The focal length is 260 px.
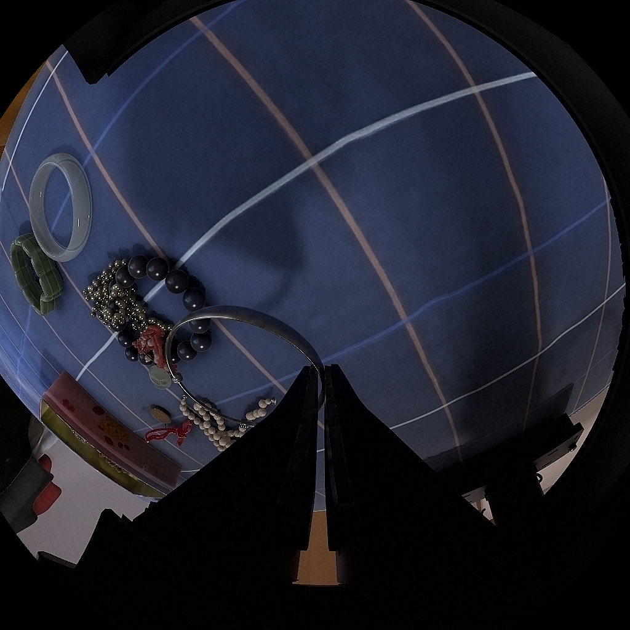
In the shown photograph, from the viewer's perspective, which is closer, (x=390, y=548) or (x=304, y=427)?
(x=390, y=548)

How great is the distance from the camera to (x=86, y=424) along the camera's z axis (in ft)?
0.610

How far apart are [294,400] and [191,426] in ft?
0.621

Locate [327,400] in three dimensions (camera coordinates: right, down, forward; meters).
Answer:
(0.003, 0.022, 0.065)

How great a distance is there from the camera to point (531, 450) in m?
0.173

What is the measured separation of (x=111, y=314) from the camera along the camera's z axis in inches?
4.99

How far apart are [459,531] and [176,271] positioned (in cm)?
14.4

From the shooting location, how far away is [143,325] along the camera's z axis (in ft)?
0.471

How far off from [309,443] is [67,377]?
319 mm

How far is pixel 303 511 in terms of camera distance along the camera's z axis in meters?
0.065

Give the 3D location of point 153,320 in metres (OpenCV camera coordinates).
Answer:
(-0.102, 0.003, 0.139)

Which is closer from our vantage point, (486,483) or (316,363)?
(316,363)

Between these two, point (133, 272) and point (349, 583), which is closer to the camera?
point (349, 583)

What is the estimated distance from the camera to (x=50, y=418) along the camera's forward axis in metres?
0.216

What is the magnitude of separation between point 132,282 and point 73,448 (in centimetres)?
36.7

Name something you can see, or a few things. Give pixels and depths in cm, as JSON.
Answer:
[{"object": "beige bead necklace", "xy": [224, 441], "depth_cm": 18.9}, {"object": "metallic bead chain", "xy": [133, 315], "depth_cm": 13.6}, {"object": "white jade bangle", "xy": [57, 251], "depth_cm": 10.9}, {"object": "metal tin box", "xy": [152, 482], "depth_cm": 21.8}, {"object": "thin metal bangle", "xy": [273, 325], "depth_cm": 8.0}, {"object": "green jade pendant", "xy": [163, 376], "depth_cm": 15.2}]

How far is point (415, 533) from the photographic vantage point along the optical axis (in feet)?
0.079

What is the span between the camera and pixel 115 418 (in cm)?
22.4
